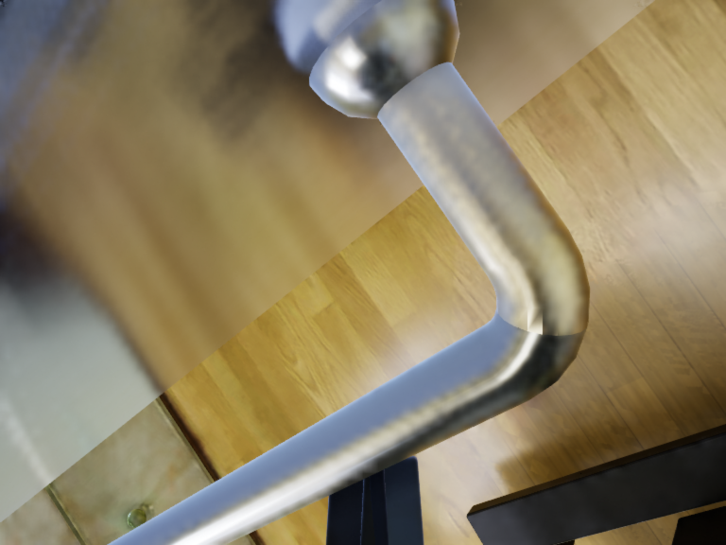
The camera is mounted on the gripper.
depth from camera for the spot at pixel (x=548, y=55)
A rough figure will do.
Somewhere near 12cm.
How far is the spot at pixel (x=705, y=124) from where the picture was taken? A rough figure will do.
The spot at pixel (x=705, y=124) sits about 77cm away.
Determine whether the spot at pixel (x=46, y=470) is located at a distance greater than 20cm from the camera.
Yes.
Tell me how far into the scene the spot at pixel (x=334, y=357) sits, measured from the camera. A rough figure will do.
I'd say 114cm.
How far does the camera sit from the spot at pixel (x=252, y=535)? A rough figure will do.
138cm, roughly.
